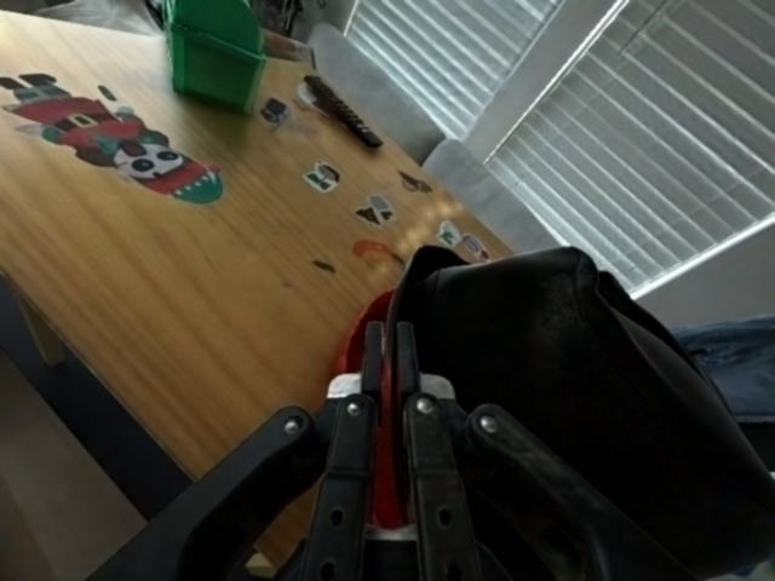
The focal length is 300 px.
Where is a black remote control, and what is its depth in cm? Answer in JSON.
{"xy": [314, 82], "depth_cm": 46.9}
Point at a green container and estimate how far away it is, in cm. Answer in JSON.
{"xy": [234, 63], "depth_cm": 31.3}
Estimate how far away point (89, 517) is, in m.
0.733
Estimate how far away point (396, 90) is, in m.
1.378
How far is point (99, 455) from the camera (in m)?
0.499
